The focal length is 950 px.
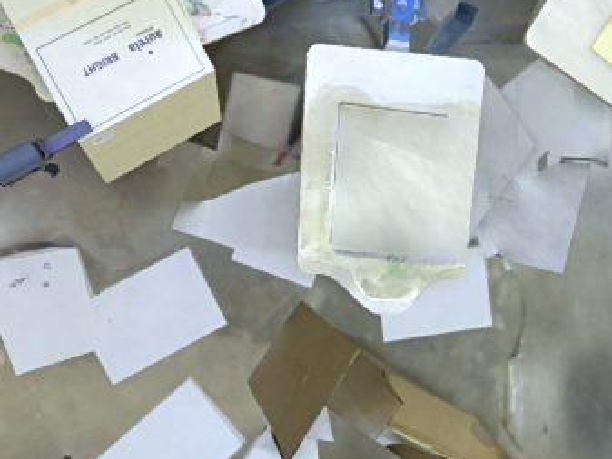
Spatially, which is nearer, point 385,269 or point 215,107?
point 385,269

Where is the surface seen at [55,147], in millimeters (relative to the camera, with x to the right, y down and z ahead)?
(-472, -158, 1855)

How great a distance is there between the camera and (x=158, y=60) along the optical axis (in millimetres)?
1894

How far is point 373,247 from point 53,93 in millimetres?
702

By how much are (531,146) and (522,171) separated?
0.290ft

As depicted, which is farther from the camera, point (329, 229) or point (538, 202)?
point (538, 202)

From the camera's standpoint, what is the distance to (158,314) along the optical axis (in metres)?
2.843

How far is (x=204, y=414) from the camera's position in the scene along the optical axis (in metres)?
2.864

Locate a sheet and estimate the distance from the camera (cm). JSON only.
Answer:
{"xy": [231, 195], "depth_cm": 287.0}

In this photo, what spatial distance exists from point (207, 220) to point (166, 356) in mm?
407

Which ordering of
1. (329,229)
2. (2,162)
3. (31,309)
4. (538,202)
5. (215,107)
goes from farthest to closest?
(538,202), (31,309), (215,107), (329,229), (2,162)

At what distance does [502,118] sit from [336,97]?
3.803 feet

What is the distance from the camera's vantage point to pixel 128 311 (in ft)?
9.286

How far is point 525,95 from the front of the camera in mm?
2999

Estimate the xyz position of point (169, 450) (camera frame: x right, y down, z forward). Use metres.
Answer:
(-0.381, 0.627, 2.851)

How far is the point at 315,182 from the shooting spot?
1.971 m

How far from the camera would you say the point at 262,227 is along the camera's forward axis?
9.453ft

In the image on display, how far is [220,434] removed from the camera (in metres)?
2.871
